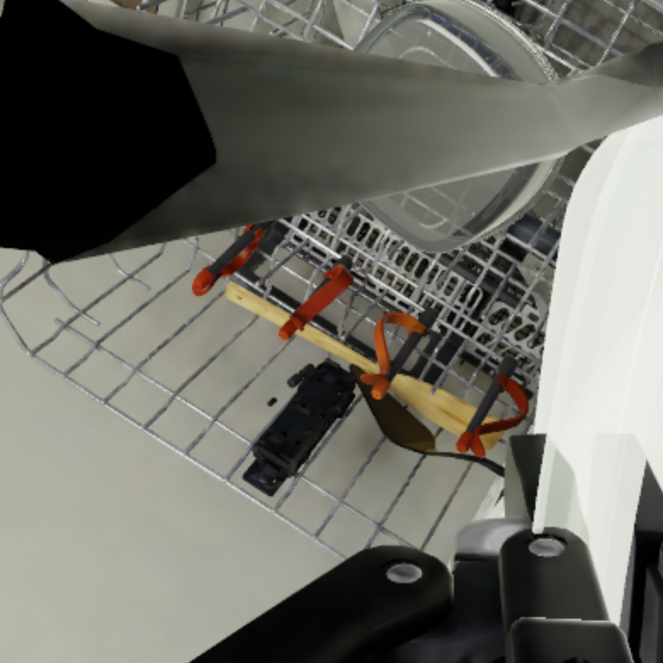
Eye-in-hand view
Comparing how far point column 82, row 487 and point column 133, row 123 are from the camera, the nearer is point column 133, row 123.
Point column 293, row 549 appears at a camera distance of 94.7 cm.
Along the camera's viewing axis, point column 123, row 532 is 90.4 cm out.
A string stretched from point column 293, row 549 to point column 82, row 487 would measure 20.4 cm.
From point column 133, row 123 to point column 301, row 432 it is 84.1 cm.
The camera is separated from point column 121, row 546 by 89.4 cm.
The picture puts point column 243, row 575 at a depth of 91.1 cm.
The distance separating point column 243, row 575 and point column 123, row 532 is roughly 11.5 cm.
